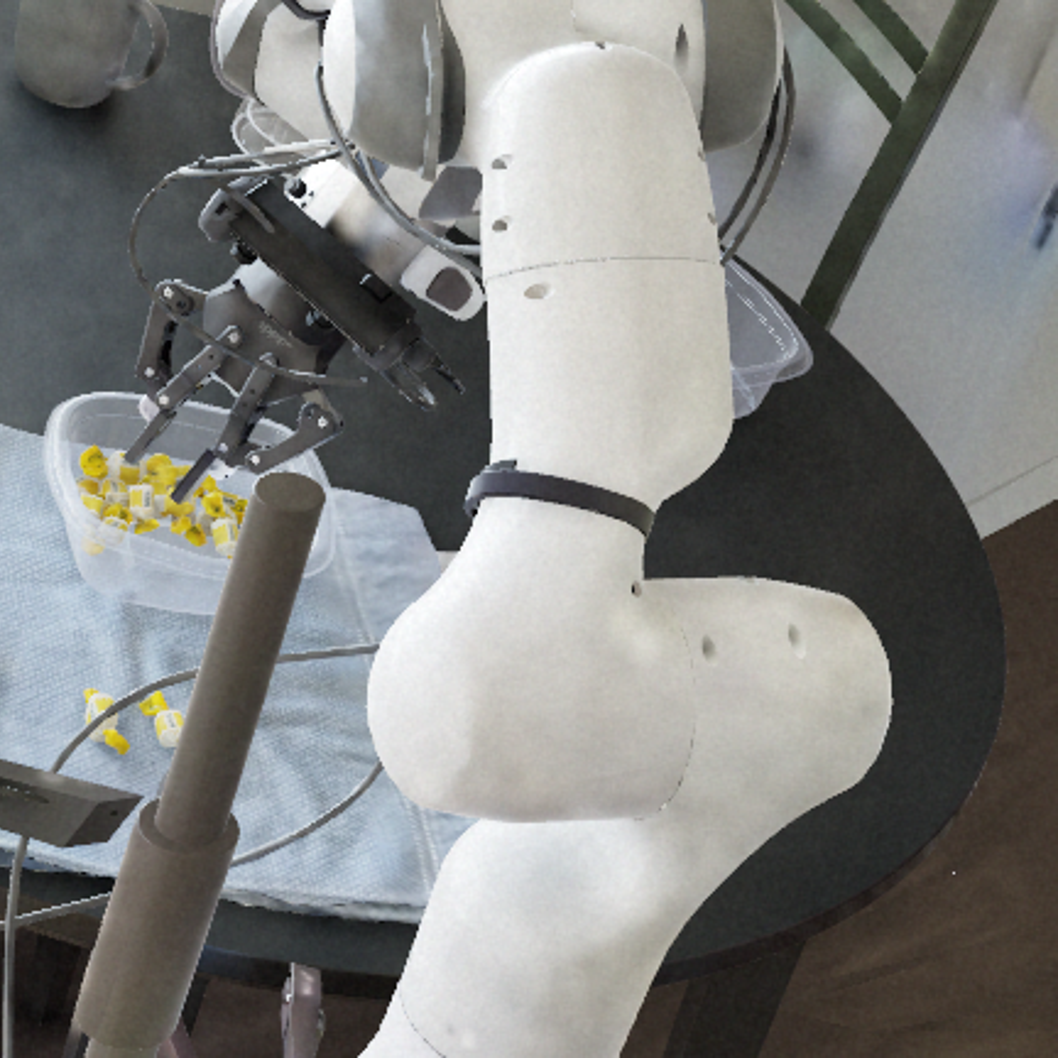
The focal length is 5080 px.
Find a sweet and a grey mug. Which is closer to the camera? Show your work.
Sweet: pixel (123, 473), depth ≈ 307.2 cm
Grey mug: pixel (79, 42), depth ≈ 344.2 cm
Depths: 307.2 < 344.2
Closer to the camera: sweet
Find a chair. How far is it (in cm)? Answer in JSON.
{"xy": [951, 50], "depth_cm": 405.4}
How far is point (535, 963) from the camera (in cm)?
234.1
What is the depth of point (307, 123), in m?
2.808
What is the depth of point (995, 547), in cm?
479.4
